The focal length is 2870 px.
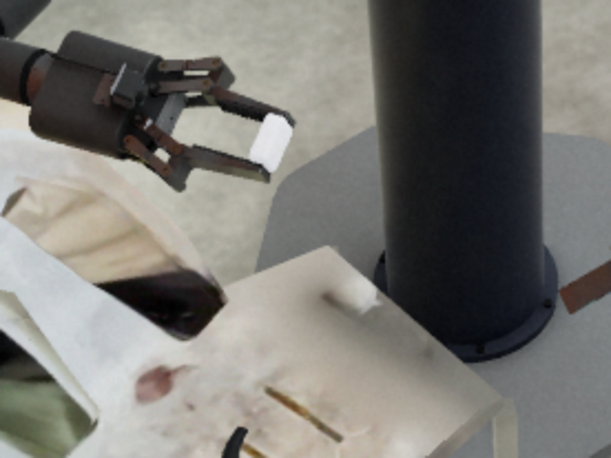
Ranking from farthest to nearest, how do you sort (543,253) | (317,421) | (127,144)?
(543,253)
(317,421)
(127,144)

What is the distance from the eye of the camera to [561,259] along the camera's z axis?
330.8 cm

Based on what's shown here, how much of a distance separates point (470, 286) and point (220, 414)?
0.531 meters

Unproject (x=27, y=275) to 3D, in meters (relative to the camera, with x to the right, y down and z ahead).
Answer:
(-0.262, 0.044, 2.712)

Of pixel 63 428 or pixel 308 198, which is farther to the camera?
pixel 308 198

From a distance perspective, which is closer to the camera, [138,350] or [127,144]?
[127,144]

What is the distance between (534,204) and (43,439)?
0.689 m

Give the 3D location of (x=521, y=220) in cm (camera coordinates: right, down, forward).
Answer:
(23.3, -1.0, 309.5)

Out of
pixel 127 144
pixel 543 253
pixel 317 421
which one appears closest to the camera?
pixel 127 144

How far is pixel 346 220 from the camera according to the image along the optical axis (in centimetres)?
336.8

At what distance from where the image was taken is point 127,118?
7.344ft

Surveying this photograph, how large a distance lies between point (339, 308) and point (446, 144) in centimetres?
28.1

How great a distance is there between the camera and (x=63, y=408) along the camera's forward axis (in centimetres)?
269.9

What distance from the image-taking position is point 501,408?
106.14 inches

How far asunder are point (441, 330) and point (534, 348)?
109 millimetres

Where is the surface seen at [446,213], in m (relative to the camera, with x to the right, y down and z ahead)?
(0.149, -0.016, 3.049)

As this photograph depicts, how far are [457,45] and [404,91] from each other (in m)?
0.105

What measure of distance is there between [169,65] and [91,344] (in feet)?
1.759

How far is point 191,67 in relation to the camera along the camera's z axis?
7.345 ft

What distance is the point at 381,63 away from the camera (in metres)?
2.928

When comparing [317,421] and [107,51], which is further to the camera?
[317,421]

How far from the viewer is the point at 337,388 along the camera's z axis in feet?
8.870

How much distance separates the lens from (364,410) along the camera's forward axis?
2.685m
